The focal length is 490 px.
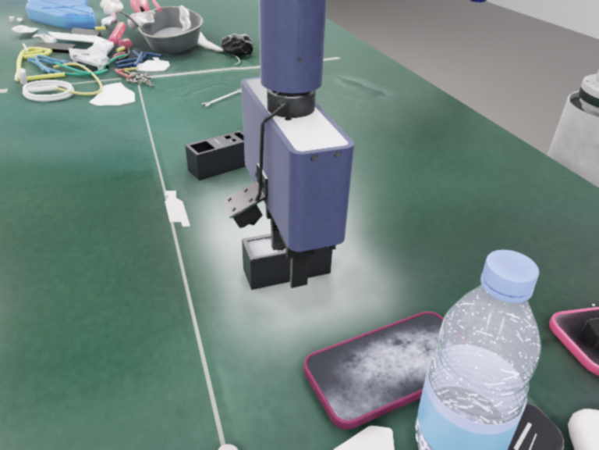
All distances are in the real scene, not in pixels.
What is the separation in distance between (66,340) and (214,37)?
1.105 metres

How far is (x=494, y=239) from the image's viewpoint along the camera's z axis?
0.646 m

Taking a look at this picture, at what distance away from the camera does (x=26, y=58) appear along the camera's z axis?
118.0cm

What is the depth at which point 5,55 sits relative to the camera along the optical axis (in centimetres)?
120.5

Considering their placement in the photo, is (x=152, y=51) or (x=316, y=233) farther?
(x=152, y=51)

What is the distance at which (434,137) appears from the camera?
89.2 cm

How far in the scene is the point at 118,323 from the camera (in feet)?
1.669

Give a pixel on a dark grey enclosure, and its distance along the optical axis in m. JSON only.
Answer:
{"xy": [227, 150], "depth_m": 0.748}

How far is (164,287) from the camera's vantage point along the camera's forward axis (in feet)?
1.818

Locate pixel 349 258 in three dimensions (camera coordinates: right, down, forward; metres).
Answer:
(0.061, 0.041, 0.605)

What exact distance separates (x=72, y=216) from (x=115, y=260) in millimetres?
123

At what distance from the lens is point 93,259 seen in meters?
0.589

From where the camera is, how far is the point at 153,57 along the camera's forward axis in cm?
122.4

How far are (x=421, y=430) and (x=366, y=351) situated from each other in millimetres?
105

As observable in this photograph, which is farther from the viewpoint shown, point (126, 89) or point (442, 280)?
point (126, 89)

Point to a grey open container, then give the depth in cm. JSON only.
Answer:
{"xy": [171, 33], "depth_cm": 136.6}

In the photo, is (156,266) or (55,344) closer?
(55,344)

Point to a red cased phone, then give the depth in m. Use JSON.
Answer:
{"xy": [363, 370], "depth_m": 0.456}

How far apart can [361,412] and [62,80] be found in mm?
985

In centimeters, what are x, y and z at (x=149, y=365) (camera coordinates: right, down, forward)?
(-14.2, 13.2, 46.7)

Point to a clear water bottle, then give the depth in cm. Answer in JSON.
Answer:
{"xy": [484, 332], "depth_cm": 30.4}

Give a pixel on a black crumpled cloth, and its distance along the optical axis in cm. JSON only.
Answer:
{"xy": [236, 45], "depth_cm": 123.8}
